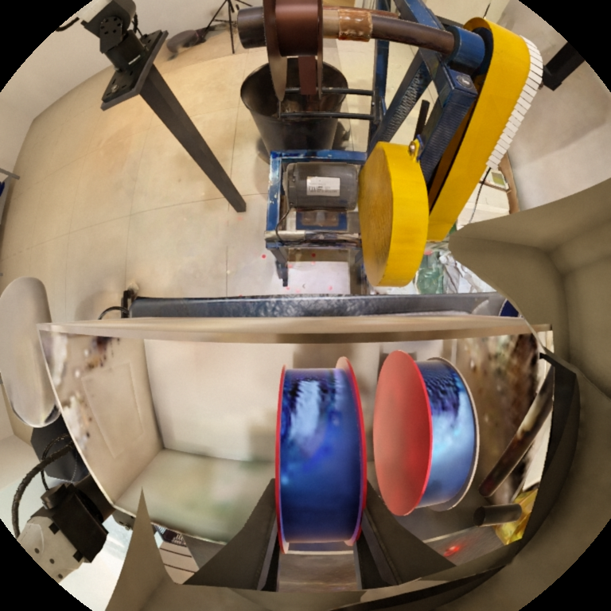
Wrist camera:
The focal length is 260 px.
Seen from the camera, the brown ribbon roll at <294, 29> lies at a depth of 157mm.
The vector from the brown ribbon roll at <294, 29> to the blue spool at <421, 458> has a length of 366mm.
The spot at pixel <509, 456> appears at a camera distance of 76mm.
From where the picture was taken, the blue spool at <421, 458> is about 88mm away.
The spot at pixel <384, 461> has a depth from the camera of 135mm.
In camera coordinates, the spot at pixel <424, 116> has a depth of 392mm.
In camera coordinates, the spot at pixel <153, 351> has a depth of 183mm.
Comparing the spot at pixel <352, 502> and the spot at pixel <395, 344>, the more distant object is the spot at pixel <395, 344>.
